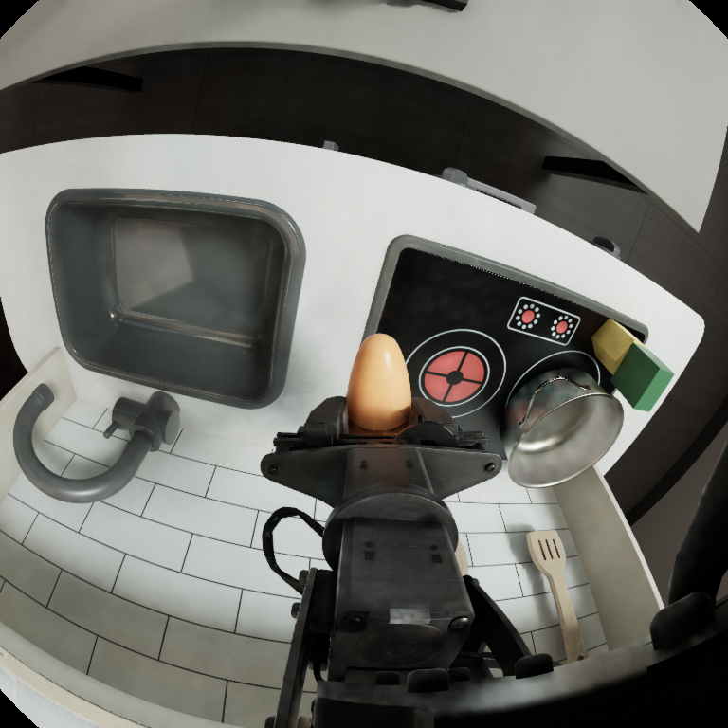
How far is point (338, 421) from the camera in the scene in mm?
153

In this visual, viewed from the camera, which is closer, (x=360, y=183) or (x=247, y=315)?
(x=360, y=183)

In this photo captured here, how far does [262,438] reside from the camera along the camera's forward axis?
1.028ft

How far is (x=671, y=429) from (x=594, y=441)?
64.44 inches

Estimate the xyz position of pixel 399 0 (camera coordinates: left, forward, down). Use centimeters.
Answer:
(-3.3, 18.0, -34.0)

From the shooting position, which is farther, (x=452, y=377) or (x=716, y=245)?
(x=716, y=245)

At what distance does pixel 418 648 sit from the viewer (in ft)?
0.173

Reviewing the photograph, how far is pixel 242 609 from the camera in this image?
187 millimetres

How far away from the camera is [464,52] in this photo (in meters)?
0.211

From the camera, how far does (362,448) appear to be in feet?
0.414

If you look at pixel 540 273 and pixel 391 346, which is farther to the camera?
pixel 540 273

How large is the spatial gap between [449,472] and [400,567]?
0.231 ft

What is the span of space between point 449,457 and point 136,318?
335mm

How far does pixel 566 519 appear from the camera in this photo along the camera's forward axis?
318 mm

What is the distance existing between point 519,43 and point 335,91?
1.593 feet

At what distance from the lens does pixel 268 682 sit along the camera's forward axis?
5.75 inches

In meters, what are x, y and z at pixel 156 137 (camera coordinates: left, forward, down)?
(0.141, 0.162, -0.154)
